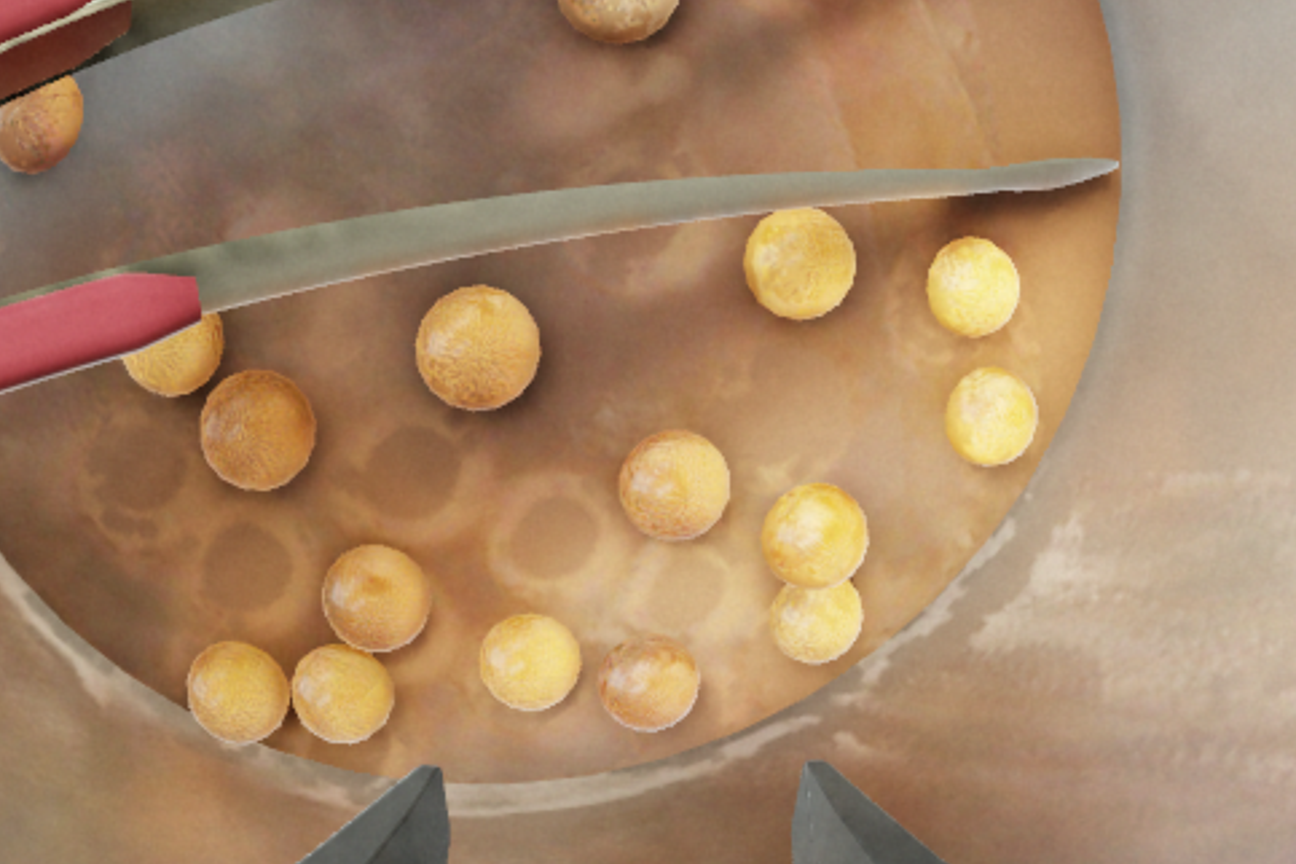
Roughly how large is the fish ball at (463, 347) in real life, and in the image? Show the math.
Physical span ~ 2.6 cm
Endpoints: (416, 347), (539, 347)
Span in pixels = 539 - 416 = 123 px
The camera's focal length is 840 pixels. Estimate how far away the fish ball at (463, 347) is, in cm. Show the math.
Distance = focal length * physical span / span in pixels = 840 * 2.6 / 123 = 17.8 cm
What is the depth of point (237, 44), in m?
0.148
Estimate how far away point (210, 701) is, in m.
0.176
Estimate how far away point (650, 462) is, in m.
0.187
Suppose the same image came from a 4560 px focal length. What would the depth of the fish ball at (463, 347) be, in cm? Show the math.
Distance = focal length * physical span / span in pixels = 4560 * 2.6 / 123 = 96.4 cm
